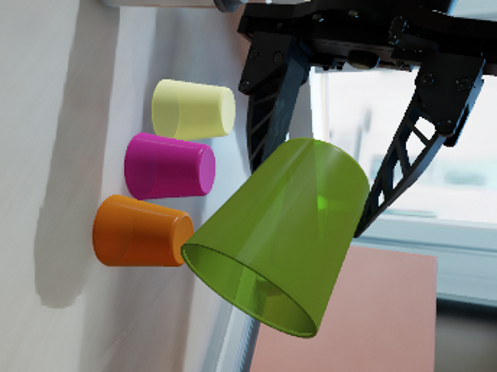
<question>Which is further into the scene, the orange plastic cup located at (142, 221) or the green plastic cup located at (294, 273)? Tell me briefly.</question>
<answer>The orange plastic cup lies farther out.</answer>
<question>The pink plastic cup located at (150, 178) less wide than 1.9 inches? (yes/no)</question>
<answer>No</answer>
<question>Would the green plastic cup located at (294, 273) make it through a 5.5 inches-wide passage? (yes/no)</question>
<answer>Yes</answer>
